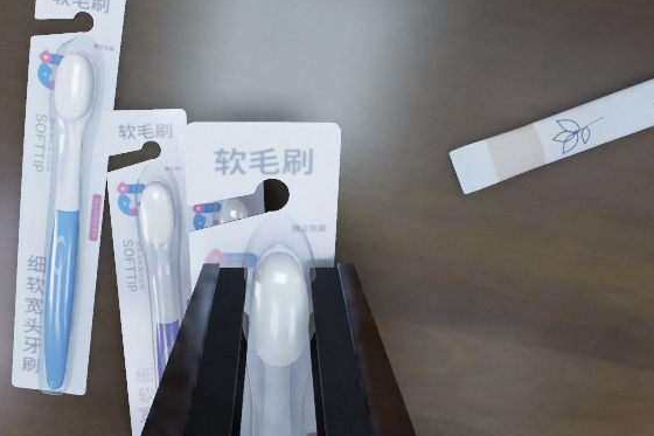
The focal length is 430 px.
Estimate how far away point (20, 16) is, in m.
0.205
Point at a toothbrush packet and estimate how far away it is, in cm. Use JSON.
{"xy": [71, 64], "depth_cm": 19.2}
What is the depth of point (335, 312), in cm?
10.0
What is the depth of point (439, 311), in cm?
24.1
